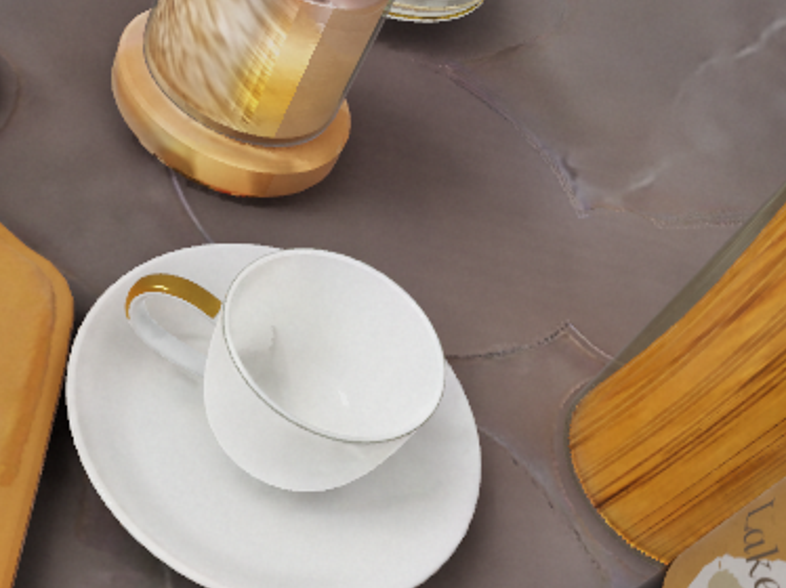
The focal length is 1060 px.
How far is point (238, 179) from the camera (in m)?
0.42
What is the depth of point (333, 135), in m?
0.45
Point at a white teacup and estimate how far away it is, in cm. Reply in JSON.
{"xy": [316, 326], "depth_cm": 37.2}
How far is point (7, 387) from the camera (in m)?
0.32
